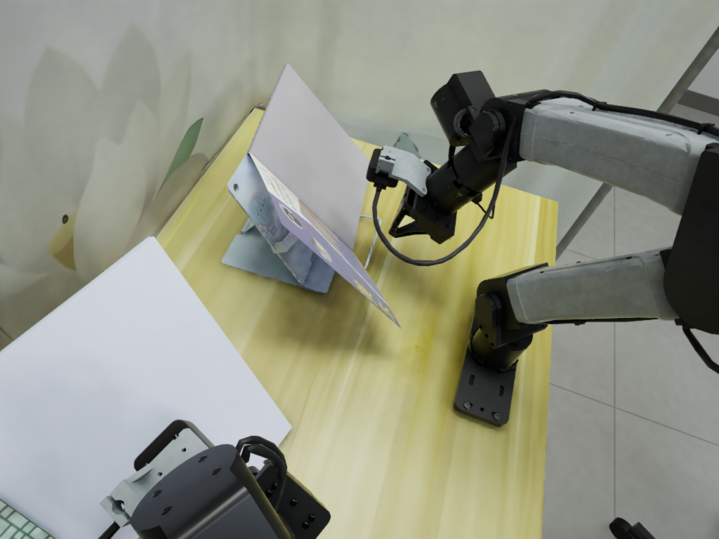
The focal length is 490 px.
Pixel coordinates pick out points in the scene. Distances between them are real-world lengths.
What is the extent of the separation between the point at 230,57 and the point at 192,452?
653 mm

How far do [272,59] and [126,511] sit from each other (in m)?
0.756

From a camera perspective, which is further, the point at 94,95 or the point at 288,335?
the point at 288,335

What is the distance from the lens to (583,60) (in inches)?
31.16

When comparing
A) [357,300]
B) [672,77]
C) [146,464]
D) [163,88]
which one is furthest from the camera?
[672,77]

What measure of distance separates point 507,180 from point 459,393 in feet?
1.777

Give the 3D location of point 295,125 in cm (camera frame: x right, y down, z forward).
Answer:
(-9.2, -20.7, 70.4)

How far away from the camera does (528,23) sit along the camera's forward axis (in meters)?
0.769

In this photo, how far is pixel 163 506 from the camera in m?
0.231

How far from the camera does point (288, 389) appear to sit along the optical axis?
24.19 inches

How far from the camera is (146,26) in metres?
0.543

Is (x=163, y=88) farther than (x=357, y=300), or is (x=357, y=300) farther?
(x=357, y=300)

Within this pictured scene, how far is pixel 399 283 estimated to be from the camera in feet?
2.425

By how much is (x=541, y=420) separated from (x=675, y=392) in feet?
4.028

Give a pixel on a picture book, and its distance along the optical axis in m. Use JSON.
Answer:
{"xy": [319, 200], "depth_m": 0.715}

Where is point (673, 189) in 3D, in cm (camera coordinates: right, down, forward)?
(22.8, -5.8, 35.7)

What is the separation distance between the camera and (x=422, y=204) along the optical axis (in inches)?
24.03

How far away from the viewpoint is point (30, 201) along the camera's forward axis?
45.6 centimetres
